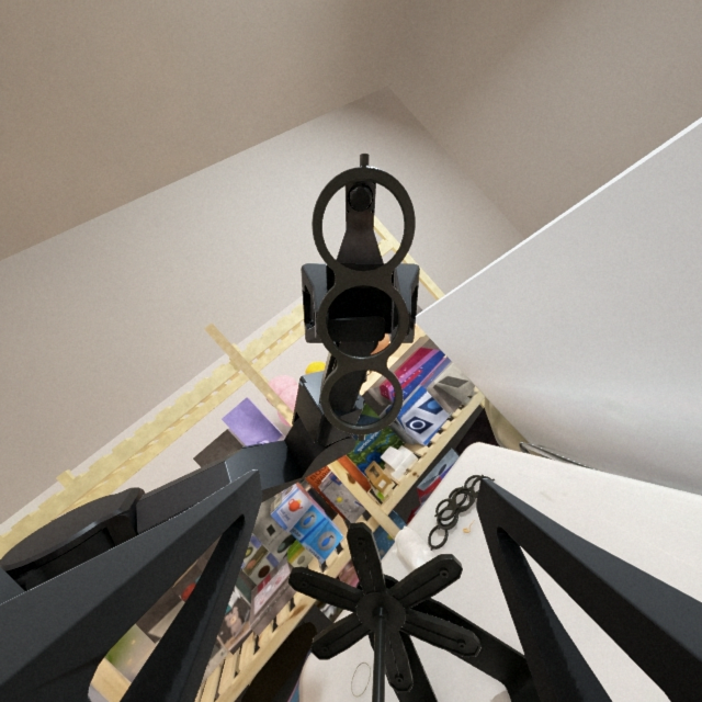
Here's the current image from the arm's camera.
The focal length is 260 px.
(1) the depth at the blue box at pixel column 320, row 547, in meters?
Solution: 1.031 meters
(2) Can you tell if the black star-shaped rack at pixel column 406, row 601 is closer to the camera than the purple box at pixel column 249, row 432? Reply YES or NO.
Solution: YES
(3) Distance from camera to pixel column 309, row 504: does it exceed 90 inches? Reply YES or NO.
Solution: NO
